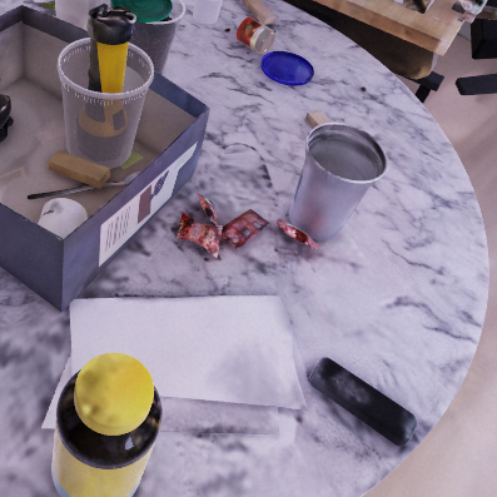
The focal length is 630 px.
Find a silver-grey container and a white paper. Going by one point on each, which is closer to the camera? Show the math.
Silver-grey container: at (334, 168), depth ≈ 79.3 cm
White paper: at (258, 327), depth ≈ 68.1 cm
Comparison: 68.1 < 79.3
Answer: white paper
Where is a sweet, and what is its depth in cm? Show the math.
Pixel: (195, 229)
Edges: (179, 228), (220, 242)
Size in the image = √((220 − 179)² + (242 − 228)²) = 43 px
True size ≈ 5.1 cm
Depth = focal length × true size / size in the image = 630 × 5.1 / 43 = 74.7 cm
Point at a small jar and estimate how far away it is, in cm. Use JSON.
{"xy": [248, 36], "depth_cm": 104.5}
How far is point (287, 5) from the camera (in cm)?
119.2
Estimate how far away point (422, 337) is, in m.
0.70
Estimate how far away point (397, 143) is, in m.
0.94
